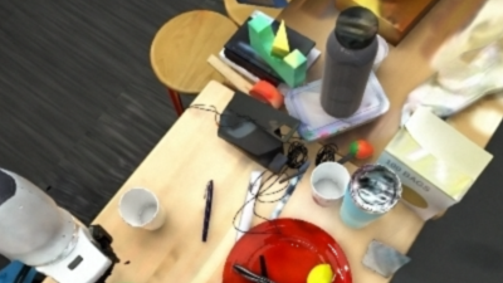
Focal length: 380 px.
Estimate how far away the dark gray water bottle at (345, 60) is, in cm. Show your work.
Physical size ≈ 8.7 cm
Edges: (324, 54), (371, 69)
Size in pixels = √((371 − 324)² + (69 − 54)²) = 49 px
Distance from the camera = focal length × physical size / size in pixels = 380 × 8.7 / 49 = 67.5 cm
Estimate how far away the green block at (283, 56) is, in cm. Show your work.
Physical size ≈ 17.1 cm
Edges: (249, 21), (305, 79)
Size in pixels = √((305 − 249)² + (79 − 21)²) = 81 px
Distance from the camera = focal length × physical size / size in pixels = 380 × 17.1 / 81 = 80.2 cm
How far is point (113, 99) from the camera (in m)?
2.065
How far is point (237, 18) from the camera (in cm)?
135.4
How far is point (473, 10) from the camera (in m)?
0.957
